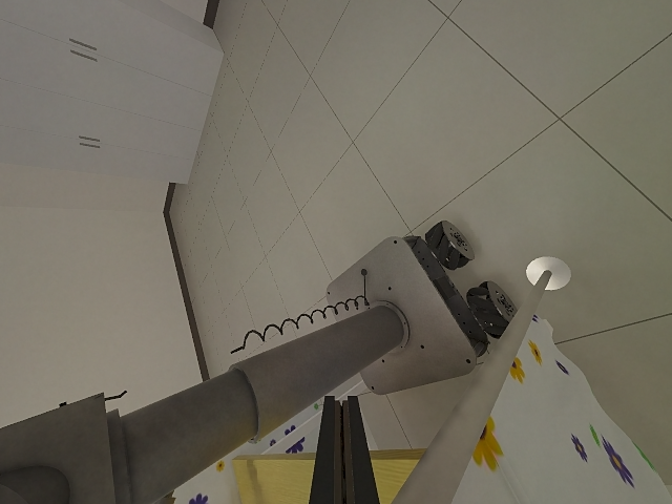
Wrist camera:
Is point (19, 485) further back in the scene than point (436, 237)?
no
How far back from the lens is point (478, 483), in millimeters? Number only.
208
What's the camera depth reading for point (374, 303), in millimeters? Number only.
920
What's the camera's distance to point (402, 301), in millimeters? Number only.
848
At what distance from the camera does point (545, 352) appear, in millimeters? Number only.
474
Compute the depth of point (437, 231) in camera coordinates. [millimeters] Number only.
862
